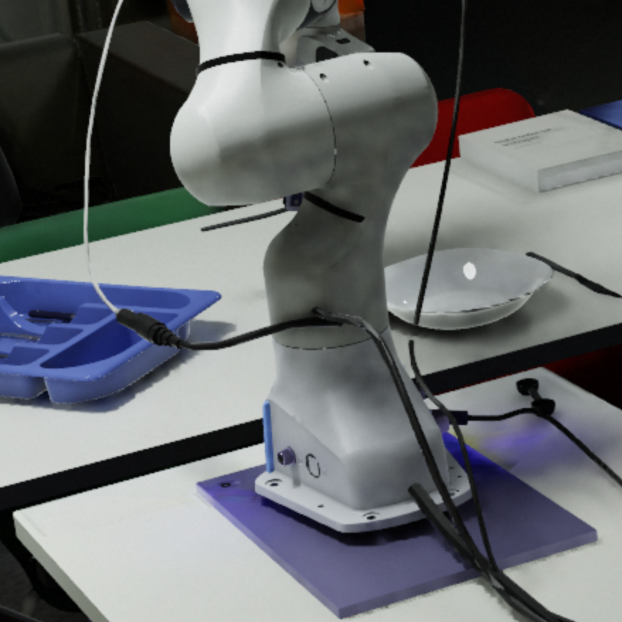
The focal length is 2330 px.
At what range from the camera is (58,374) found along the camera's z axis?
2542 millimetres

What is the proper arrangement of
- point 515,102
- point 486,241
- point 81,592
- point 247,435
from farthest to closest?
point 515,102 > point 486,241 > point 247,435 > point 81,592

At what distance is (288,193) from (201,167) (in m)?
0.091

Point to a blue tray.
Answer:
[92,346]

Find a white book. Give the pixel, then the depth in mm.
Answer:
(529, 155), 3199 mm

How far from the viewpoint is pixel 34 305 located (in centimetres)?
287.8

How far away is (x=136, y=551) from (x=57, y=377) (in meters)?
0.444

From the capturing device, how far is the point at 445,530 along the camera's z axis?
202.0 centimetres

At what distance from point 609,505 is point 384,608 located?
267 mm

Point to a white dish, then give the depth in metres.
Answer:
[449, 295], 2.771 metres

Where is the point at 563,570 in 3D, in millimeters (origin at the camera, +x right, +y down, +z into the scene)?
(217, 223, 2008)

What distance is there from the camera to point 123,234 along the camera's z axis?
322.6 cm

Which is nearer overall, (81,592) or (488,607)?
(488,607)

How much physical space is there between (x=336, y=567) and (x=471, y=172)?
4.331ft

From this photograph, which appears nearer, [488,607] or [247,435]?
[488,607]

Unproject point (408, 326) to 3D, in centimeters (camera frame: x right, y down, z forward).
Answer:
(11.3, 1.8, 270.0)

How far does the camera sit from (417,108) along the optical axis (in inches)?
82.70

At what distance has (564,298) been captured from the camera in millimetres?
2733

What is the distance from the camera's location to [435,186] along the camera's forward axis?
322.6 centimetres

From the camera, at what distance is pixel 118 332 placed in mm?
2706
